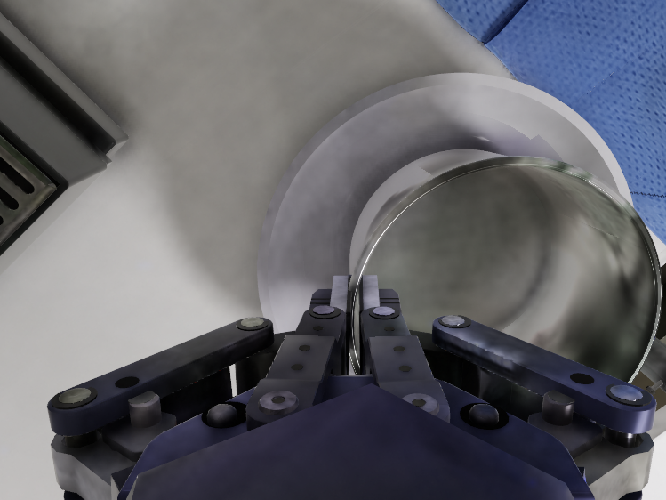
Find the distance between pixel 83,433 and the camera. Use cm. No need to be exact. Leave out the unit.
12
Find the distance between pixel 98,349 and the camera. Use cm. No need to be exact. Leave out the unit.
29
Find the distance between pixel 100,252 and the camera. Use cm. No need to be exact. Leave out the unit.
28
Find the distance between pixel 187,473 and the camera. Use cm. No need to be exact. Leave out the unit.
7
